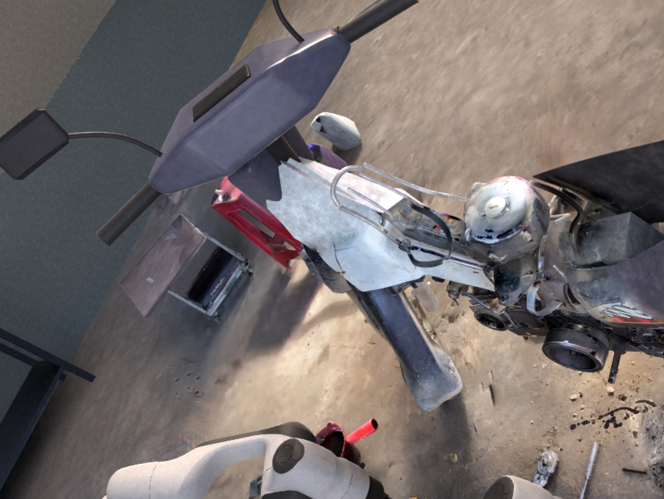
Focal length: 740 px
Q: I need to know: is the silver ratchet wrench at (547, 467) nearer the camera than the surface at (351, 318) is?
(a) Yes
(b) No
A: (a)
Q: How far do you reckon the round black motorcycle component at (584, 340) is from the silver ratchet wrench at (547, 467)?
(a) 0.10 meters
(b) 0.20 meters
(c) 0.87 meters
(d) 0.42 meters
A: (d)
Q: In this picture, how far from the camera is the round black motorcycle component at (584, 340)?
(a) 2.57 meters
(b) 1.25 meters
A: (b)
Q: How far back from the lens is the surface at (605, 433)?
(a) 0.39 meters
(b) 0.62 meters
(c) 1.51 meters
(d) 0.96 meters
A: (c)
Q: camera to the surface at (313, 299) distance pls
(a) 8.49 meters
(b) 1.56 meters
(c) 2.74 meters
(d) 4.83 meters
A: (c)
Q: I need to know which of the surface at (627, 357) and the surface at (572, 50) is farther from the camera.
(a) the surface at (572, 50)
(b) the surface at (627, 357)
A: (a)
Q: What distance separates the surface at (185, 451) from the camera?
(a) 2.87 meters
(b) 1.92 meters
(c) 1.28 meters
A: (a)
